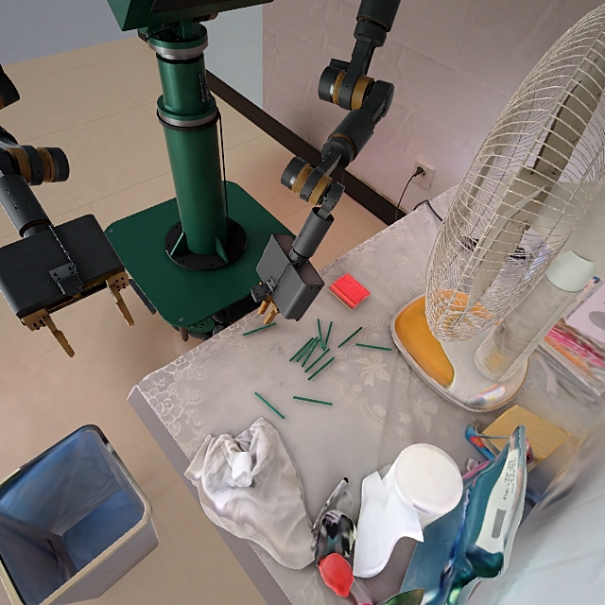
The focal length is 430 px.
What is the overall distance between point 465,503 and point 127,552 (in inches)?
26.63

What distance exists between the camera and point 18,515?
888 millimetres

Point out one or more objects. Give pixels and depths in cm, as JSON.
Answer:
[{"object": "white paper roll", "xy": [404, 512], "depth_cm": 60.1}, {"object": "grey towel", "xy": [266, 497], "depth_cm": 65.8}, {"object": "table fan", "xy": [440, 344], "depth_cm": 84.8}]

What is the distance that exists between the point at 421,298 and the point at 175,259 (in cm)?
73.8

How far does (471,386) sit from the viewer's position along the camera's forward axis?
0.80m

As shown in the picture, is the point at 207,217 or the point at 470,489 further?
the point at 207,217

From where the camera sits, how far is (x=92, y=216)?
1.921 ft

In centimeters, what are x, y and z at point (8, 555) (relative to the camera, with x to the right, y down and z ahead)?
(-53.3, 45.9, 77.6)

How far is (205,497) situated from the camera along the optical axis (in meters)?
0.65

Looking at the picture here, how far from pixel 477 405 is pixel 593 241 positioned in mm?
365

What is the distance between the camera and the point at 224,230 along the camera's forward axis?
4.232 ft

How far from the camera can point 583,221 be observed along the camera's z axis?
55.8 cm

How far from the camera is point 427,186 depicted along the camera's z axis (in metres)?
1.57

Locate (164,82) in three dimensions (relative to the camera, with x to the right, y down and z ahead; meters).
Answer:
(-0.301, -0.478, 0.930)

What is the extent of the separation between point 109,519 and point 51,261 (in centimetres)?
79.9

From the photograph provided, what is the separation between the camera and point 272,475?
0.69m

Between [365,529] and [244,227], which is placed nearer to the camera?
[365,529]

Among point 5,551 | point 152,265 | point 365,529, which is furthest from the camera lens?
point 152,265
